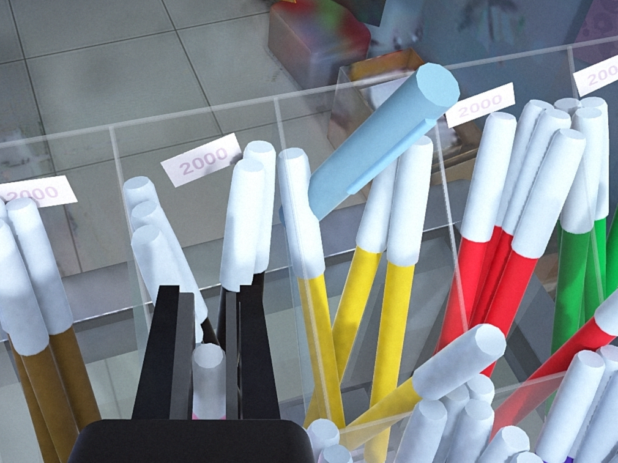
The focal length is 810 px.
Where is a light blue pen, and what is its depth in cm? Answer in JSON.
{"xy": [391, 119], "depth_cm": 19.0}
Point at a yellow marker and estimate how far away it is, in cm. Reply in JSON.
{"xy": [485, 342], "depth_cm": 18.1}
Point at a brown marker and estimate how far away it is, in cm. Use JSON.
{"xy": [3, 277], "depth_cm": 20.6}
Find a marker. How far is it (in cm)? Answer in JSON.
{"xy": [570, 394], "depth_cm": 23.2}
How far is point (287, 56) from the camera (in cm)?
204.4
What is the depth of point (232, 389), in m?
0.139
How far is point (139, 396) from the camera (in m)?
0.138
